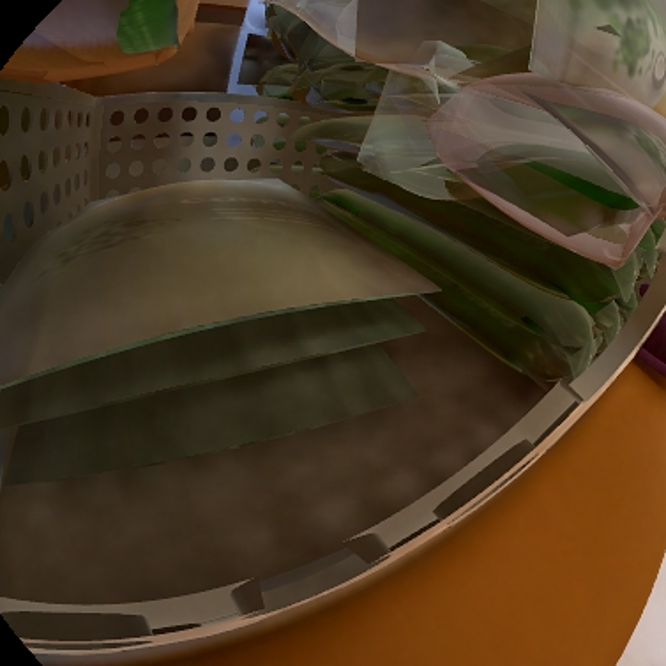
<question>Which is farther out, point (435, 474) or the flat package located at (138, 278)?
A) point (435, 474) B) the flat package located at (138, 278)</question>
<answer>A</answer>
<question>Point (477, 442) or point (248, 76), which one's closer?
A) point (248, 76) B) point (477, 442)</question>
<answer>B</answer>
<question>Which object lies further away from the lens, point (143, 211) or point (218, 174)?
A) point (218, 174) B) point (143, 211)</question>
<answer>A</answer>
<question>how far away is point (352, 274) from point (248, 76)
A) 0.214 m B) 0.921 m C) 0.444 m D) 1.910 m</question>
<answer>A</answer>
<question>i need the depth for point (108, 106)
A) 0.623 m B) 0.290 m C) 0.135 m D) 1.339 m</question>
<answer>C</answer>
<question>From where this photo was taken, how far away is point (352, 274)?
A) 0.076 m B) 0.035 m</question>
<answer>A</answer>
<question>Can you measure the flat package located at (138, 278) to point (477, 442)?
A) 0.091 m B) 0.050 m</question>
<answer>A</answer>
